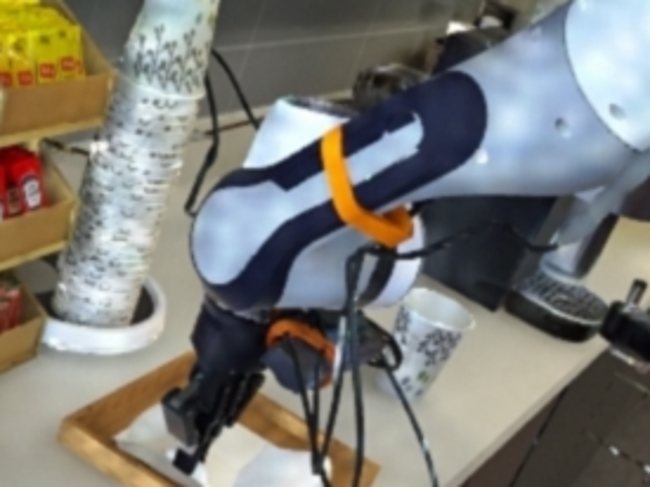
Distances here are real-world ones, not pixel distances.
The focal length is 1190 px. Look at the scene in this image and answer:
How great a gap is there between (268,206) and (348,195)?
0.070m

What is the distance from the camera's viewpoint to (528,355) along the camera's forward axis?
1.651 meters

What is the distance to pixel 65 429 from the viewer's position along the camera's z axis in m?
1.070

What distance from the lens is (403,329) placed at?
136.8cm

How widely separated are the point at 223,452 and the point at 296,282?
0.362 m

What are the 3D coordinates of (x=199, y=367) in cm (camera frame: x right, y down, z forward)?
(-10.5, 10.5, 99.7)

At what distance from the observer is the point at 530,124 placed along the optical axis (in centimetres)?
70.9

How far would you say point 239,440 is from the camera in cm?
117.1

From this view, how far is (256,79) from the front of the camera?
182.8 cm

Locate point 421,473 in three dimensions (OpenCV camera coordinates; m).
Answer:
(0.103, 0.245, 1.268)

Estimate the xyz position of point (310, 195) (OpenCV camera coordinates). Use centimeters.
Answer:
(-1.0, -3.1, 77.9)

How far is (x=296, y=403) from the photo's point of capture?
1.305 metres

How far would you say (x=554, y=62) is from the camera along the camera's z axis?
702 mm

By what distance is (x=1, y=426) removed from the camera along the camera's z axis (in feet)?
3.490
